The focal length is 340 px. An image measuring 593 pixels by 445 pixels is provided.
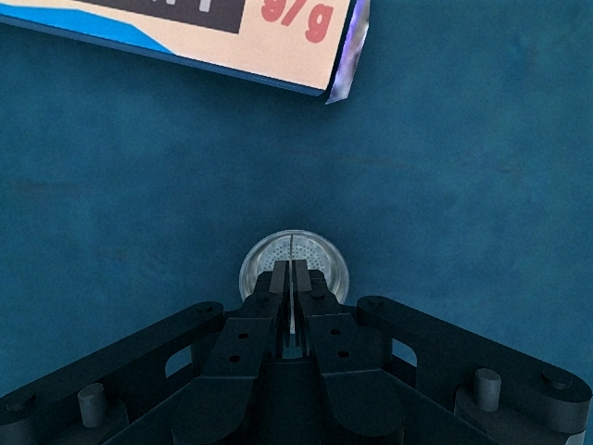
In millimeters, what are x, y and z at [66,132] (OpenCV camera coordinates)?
(-123, -48, 182)

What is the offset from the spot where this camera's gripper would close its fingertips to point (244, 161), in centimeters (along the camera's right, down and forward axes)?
(-2.6, -6.2, 3.3)

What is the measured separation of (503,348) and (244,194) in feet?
0.464

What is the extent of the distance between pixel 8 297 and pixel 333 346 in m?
0.222

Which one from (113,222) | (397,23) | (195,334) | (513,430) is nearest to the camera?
(513,430)

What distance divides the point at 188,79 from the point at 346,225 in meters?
0.115

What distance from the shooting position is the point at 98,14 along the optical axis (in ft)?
0.432

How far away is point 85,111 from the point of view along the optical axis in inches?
7.09

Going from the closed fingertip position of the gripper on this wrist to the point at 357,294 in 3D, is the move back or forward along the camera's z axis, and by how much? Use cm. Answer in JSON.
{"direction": "forward", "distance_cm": 5.3}

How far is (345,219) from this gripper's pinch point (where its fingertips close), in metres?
0.059

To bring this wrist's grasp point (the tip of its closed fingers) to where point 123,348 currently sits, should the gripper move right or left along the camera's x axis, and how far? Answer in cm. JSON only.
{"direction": "left", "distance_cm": 4.3}

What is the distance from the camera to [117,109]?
18.0 centimetres

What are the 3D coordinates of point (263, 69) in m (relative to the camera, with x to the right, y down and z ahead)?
(-0.013, -0.061, 0.137)

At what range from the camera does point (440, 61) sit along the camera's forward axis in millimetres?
174

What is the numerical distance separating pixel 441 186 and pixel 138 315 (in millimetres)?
194

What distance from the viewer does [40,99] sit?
0.178 meters

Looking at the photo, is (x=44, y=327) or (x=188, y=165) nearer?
(x=188, y=165)

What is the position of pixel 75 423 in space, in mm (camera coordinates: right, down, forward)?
(-49, 44, 75)

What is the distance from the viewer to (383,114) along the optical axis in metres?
0.181

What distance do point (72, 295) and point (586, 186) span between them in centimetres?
30.4

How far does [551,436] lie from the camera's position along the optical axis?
0.068 metres

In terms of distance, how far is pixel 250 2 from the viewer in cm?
13.1

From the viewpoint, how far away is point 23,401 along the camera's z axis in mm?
69

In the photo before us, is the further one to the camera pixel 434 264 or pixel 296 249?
pixel 434 264

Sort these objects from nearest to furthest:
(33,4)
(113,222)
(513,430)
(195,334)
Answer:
(513,430), (195,334), (33,4), (113,222)

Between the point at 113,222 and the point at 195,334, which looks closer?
the point at 195,334

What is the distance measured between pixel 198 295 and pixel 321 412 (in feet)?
0.500
